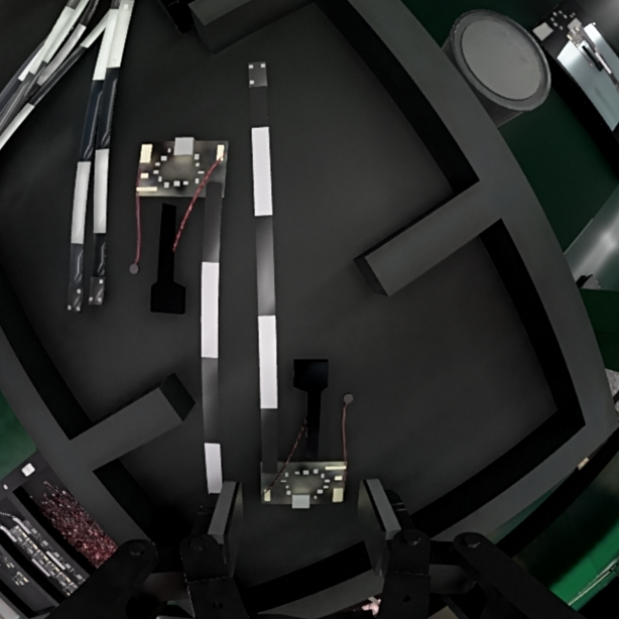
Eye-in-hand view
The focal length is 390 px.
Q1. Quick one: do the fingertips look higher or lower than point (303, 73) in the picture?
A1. lower

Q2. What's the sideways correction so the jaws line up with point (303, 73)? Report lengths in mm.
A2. right: 1 mm

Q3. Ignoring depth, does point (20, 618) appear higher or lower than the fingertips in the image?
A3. lower

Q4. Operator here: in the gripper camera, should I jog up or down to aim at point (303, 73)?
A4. up

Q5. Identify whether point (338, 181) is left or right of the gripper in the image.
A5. right

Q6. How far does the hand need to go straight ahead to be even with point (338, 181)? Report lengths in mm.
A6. 12 mm

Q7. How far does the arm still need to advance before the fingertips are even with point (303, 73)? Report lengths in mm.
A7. 12 mm

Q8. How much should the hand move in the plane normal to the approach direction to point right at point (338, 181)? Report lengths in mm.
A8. right: 14 mm; up: 127 mm

